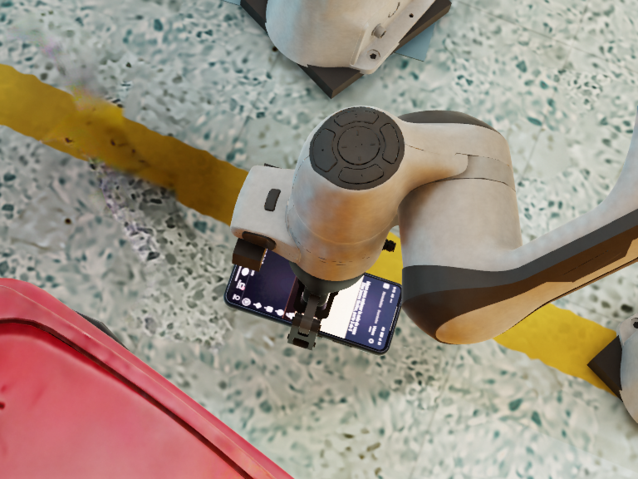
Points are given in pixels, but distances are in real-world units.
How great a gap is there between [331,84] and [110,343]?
0.687 m

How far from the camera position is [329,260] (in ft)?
3.645

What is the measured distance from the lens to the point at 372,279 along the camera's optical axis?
4.356 ft

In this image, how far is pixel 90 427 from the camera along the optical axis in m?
0.898

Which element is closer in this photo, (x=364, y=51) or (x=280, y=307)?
(x=280, y=307)

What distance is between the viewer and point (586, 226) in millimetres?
971

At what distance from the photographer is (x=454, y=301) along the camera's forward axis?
3.319ft

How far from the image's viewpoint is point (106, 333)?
106.1 centimetres

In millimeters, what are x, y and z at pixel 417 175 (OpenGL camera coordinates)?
(75, 49, -1027)

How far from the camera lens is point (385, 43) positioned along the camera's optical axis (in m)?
1.653

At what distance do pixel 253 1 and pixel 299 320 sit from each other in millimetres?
589

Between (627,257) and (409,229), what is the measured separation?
17.0cm

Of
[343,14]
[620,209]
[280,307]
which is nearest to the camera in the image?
[620,209]

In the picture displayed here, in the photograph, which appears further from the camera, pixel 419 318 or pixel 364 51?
pixel 364 51

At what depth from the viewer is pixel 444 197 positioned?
1038mm

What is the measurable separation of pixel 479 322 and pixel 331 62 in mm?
675

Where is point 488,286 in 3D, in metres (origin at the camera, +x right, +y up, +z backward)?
(0.126, -0.035, -1.003)

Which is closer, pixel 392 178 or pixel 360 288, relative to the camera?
pixel 392 178

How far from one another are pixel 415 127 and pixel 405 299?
133mm

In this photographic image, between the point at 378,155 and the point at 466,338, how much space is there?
0.525 ft

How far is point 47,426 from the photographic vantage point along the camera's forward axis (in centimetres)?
89.7

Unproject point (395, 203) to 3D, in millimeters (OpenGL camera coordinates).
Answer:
(59, 28, -1043)

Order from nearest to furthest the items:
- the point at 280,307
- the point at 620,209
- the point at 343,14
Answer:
1. the point at 620,209
2. the point at 280,307
3. the point at 343,14
